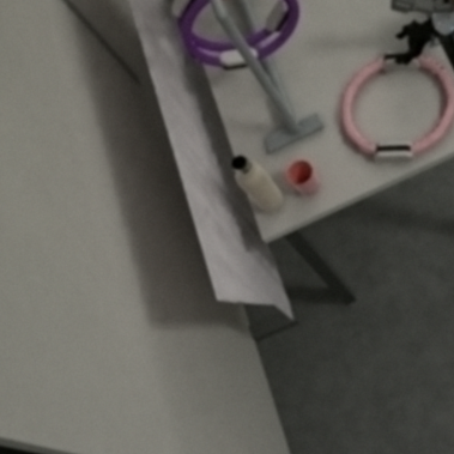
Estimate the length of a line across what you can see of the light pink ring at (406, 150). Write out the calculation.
Physical size ~ 28.0 cm
Edge pixels: (358, 146), (440, 64)
Size in pixels = sqrt((440 - 358)**2 + (146 - 64)**2) = 116 px
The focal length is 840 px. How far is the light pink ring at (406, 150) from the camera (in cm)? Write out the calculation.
Depth = focal length * physical size / size in pixels = 840 * 28.0 / 116 = 202.8 cm
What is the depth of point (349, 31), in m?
2.18
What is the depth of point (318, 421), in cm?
259.3
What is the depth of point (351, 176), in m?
2.03
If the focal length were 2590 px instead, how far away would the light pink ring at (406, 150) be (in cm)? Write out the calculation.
Depth = focal length * physical size / size in pixels = 2590 * 28.0 / 116 = 625.2 cm
